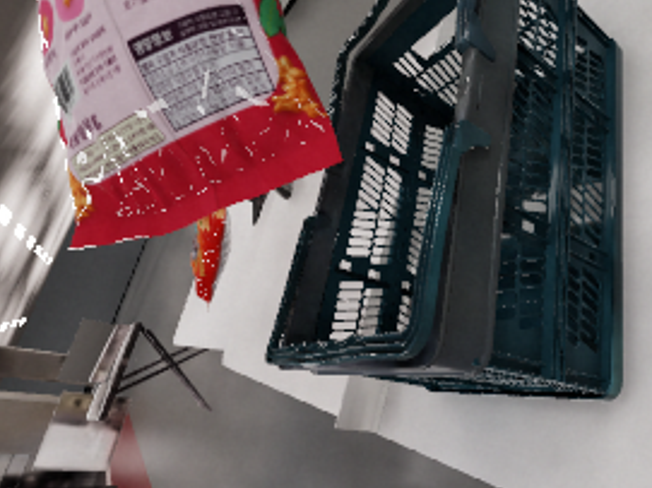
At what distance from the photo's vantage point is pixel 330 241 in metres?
0.393

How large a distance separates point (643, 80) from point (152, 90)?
32.9 centimetres

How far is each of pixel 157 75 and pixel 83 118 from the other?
0.184ft

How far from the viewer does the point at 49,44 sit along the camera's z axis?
28.3 centimetres

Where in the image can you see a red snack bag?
(174,126)

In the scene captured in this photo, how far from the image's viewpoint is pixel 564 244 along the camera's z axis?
0.778 feet

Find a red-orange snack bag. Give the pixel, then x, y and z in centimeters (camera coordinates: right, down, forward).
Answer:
[205, 258], at (-15.7, 2.8, 82.8)

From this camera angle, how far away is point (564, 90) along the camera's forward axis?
0.274m

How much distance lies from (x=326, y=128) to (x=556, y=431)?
25.0 centimetres

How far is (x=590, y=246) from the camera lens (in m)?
0.253

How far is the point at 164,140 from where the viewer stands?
0.831 feet

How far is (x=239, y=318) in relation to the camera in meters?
1.176

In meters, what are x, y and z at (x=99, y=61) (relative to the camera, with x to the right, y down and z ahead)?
(-0.088, -0.081, 0.253)

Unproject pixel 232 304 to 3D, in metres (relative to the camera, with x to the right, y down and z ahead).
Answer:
(-0.217, 0.187, 1.497)

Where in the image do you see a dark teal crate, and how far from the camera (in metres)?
(506,215), 0.233 metres

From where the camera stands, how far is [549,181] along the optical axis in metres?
0.254
